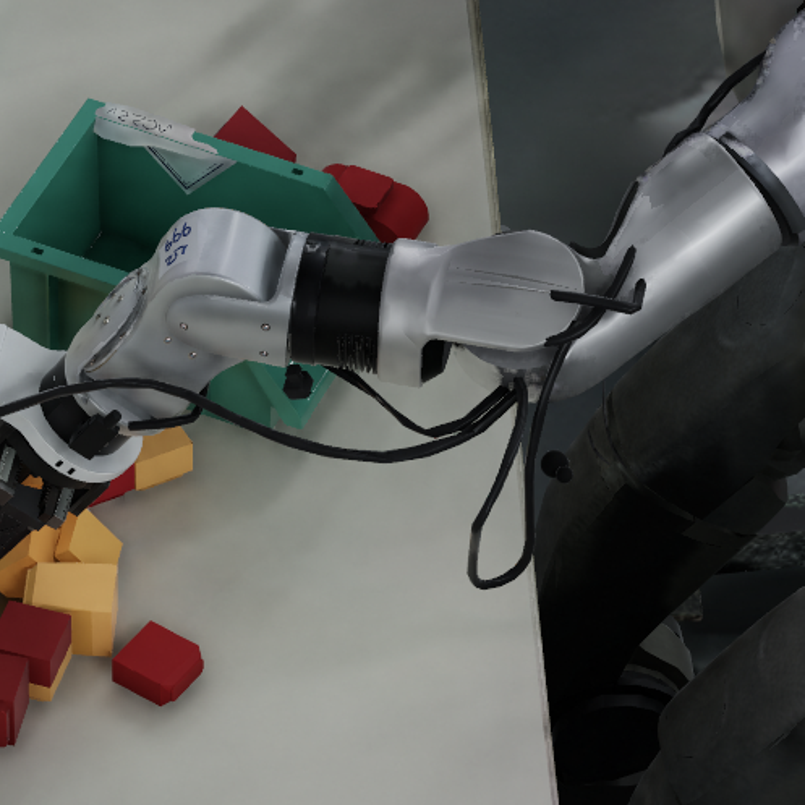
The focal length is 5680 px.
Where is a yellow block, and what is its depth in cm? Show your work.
Location: (89, 585)
Edges: (36, 606), (116, 611)
Apparent span = √((116 - 36)² + (611 - 606)²) = 80 px
Real span ≈ 3.9 cm
Distance = focal length · real span / apparent span = 5680 · 3.9 / 80 = 276.9 cm
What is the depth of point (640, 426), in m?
3.072
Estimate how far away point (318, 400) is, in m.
2.810
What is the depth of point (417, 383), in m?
2.557
